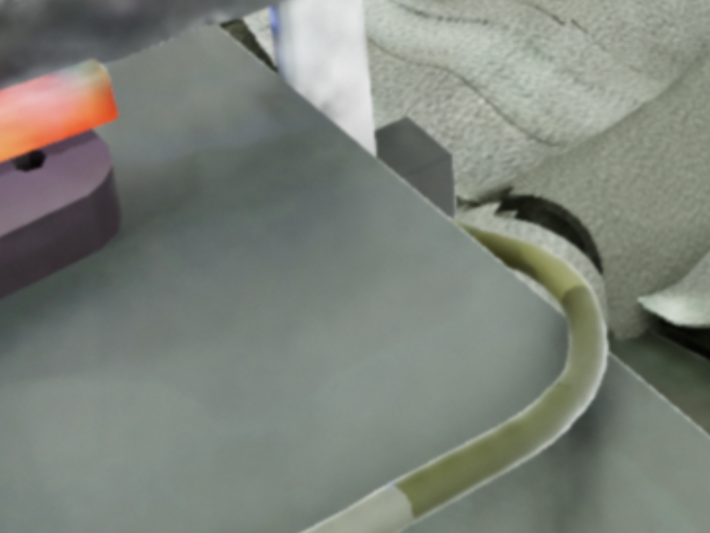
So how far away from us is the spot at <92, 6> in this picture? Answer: Approximately 26.5 centimeters.
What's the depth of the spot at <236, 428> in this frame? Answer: Approximately 23.6 centimeters.
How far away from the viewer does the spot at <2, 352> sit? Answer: Approximately 24.9 centimeters.
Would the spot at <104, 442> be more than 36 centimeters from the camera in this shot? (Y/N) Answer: N.
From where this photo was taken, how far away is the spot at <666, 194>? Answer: Approximately 61.0 centimeters.
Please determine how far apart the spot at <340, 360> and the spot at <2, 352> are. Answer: Approximately 5.3 centimeters.
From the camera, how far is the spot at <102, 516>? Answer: Approximately 22.5 centimeters.
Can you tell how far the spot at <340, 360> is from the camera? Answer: Approximately 24.5 centimeters.
